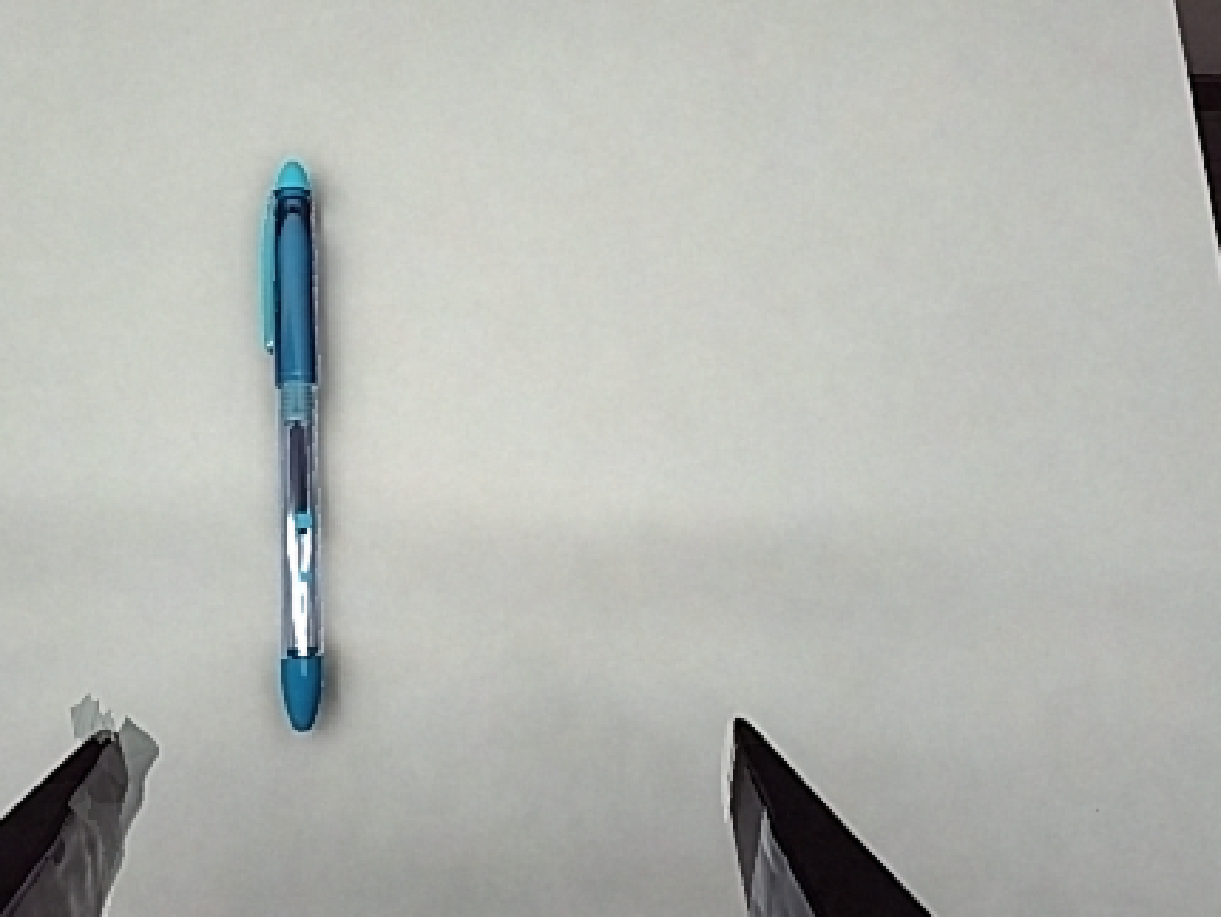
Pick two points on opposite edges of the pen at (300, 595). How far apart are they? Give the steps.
Physical size ≈ 8.7 cm
Opposite edges: (295, 383), (304, 732)
Apparent size = √((304 − 295)² + (732 − 383)²) = 349 px
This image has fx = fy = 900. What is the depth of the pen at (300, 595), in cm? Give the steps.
Depth = focal length × physical size / apparent size = 900 × 8.7 / 349 = 22.4 cm
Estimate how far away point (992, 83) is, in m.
0.267
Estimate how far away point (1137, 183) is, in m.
0.259
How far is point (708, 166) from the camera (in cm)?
26.4
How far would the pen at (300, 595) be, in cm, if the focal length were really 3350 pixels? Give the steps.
Depth = focal length × physical size / apparent size = 3350 × 8.7 / 349 = 83.5 cm
